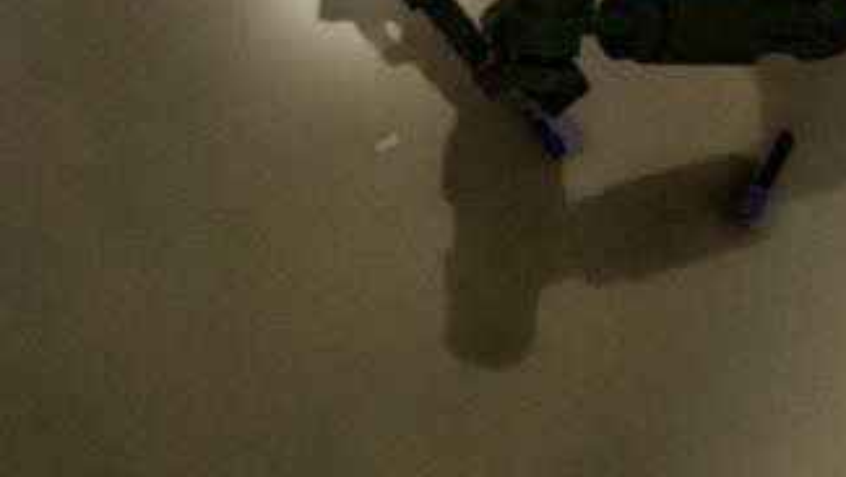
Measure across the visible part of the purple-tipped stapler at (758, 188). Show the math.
Real size ~ 9.5 cm
Edges: (739, 228), (788, 130)
Size in pixels = sqrt((788 - 739)**2 + (228 - 130)**2) = 110 px
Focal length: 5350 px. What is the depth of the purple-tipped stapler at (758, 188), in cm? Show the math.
Depth = focal length * real size / size in pixels = 5350 * 9.5 / 110 = 462.0 cm
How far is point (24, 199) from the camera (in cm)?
452.1
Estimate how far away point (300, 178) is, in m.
4.55
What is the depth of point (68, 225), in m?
4.52
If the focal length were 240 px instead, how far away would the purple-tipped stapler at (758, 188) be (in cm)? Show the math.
Depth = focal length * real size / size in pixels = 240 * 9.5 / 110 = 20.7 cm
